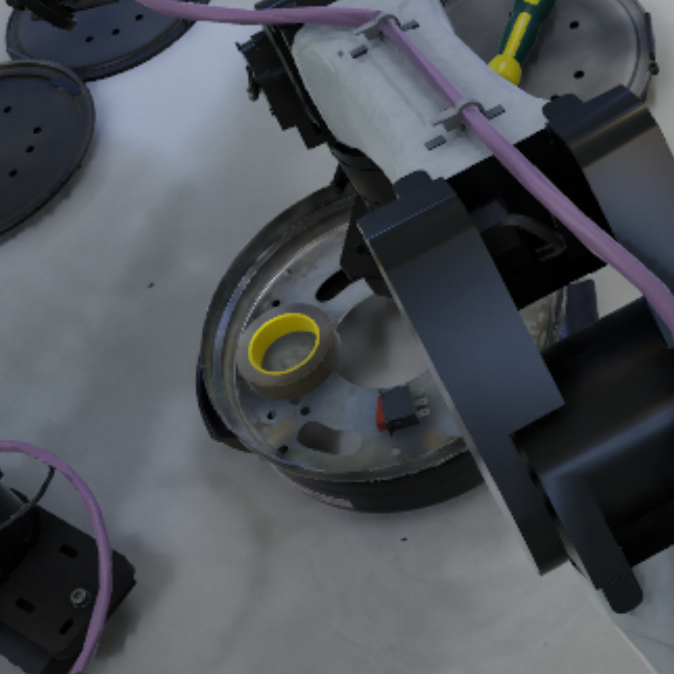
For this image, is the surface at (491, 182) less than 20 inches away from the camera? Answer: yes
I want to know how far the surface at (514, 19) is from the camera. (in inches) Answer: roughly 39 inches
How far is the surface at (42, 36) from me, looking through this camera (inches)? Answer: roughly 49 inches
What's the depth of the surface at (643, 21) in this frame (inches)? Answer: roughly 39 inches
The surface at (245, 332) vs the surface at (23, 59), which is nearer the lens? Answer: the surface at (245, 332)
